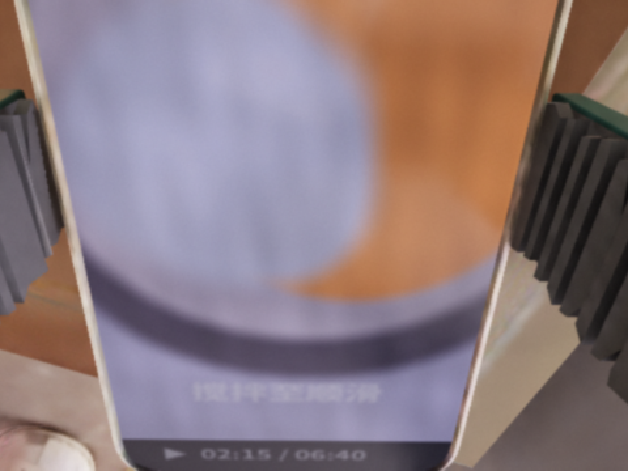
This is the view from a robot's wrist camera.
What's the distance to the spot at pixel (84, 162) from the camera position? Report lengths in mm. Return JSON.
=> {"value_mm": 74}
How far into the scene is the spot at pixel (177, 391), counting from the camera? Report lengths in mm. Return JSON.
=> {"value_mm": 97}
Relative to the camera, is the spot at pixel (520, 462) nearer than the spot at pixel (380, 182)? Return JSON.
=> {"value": false}
